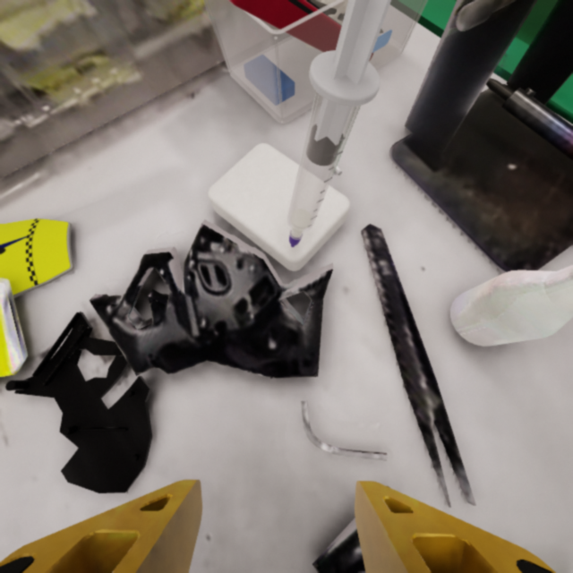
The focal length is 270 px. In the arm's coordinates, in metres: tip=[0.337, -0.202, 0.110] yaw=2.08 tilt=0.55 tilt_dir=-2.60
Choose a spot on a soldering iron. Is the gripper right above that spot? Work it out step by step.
Soldering iron: at (562, 129)
Where the gripper would land: (282, 452)
Offset right in the picture ≈ 0.146 m
Offset up in the picture ≈ 0.153 m
Picture right, in the arm's axes = (cos(yaw), sin(yaw)) = (cos(2.08), sin(2.08)) = (-0.487, 0.873)
Picture up, in the arm's axes = (-sin(yaw), cos(yaw)) = (-0.873, -0.487)
Move = offset right × picture right + offset up × picture up = 0.146 × (-0.487, 0.873) + 0.153 × (-0.873, -0.487) = (-0.205, 0.053) m
New position = tip + move = (0.337, -0.202) + (-0.205, 0.053) = (0.132, -0.149) m
Distance to move = √((-0.205)² + 0.053²) = 0.212 m
Lined up (within 0.02 m)? 0.212 ≥ 0.02, so no
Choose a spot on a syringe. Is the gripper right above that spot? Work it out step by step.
Syringe: at (336, 105)
Where the gripper would land: (282, 452)
Offset right in the picture ≈ 0.014 m
Offset up in the picture ≈ 0.089 m
Picture right, in the arm's axes = (cos(yaw), sin(yaw)) = (cos(2.08), sin(2.08)) = (-0.487, 0.873)
Picture up, in the arm's axes = (-sin(yaw), cos(yaw)) = (-0.873, -0.487)
Move = offset right × picture right + offset up × picture up = 0.014 × (-0.487, 0.873) + 0.089 × (-0.873, -0.487) = (-0.085, -0.031) m
New position = tip + move = (0.337, -0.202) + (-0.085, -0.031) = (0.252, -0.233) m
Distance to move = √((-0.085)² + (-0.031)²) = 0.090 m
Lined up (within 0.02 m)? 0.090 ≥ 0.02, so no
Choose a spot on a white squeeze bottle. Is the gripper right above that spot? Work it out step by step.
White squeeze bottle: at (513, 299)
Where the gripper would land: (282, 452)
Offset right in the picture ≈ 0.087 m
Offset up in the picture ≈ 0.059 m
Picture right, in the arm's axes = (cos(yaw), sin(yaw)) = (cos(2.08), sin(2.08)) = (-0.487, 0.873)
Picture up, in the arm's axes = (-sin(yaw), cos(yaw)) = (-0.873, -0.487)
Move = offset right × picture right + offset up × picture up = 0.087 × (-0.487, 0.873) + 0.059 × (-0.873, -0.487) = (-0.094, 0.047) m
New position = tip + move = (0.337, -0.202) + (-0.094, 0.047) = (0.243, -0.155) m
Distance to move = √((-0.094)² + 0.047²) = 0.105 m
Lined up (within 0.02 m)? 0.105 ≥ 0.02, so no
